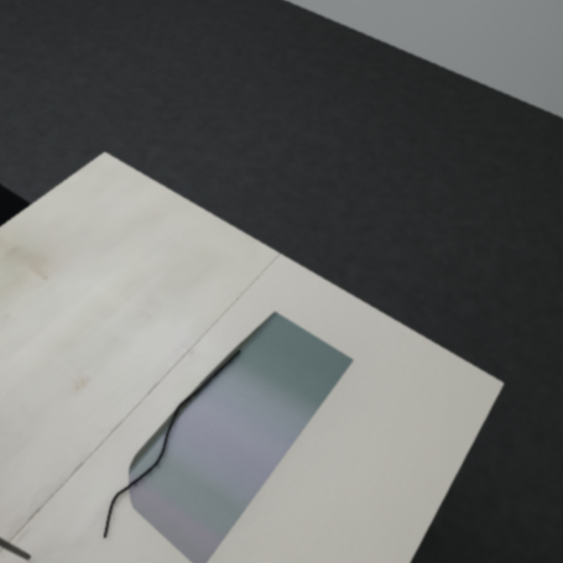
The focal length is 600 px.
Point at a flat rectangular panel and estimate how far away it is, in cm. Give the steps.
Pixel: (214, 434)
Edge pixels: (159, 532), (305, 330)
Size in pixels = √((305 − 159)² + (532 − 330)²) = 249 px
True size ≈ 49.6 cm
Distance = focal length × true size ÷ size in pixels = 600 × 49.6 ÷ 249 = 119.5 cm
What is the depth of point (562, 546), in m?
1.791
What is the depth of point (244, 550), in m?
1.025
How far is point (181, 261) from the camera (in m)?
1.389
